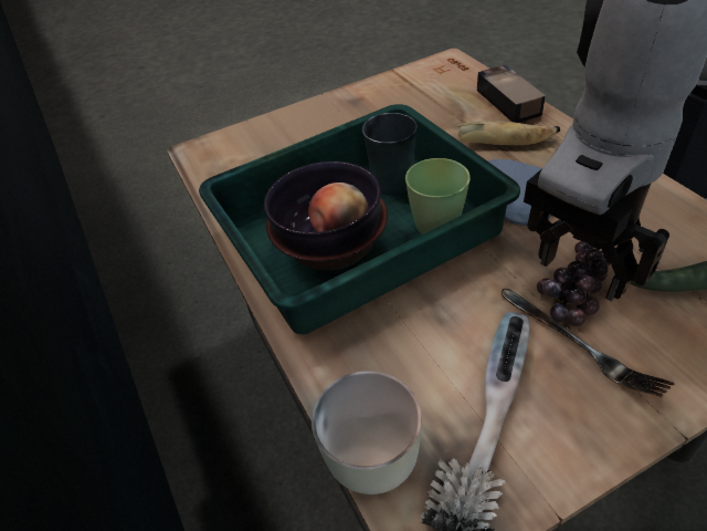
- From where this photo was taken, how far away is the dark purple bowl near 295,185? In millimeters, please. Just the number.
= 753
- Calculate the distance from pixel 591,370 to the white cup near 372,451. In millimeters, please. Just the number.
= 244
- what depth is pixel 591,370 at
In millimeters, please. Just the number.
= 592
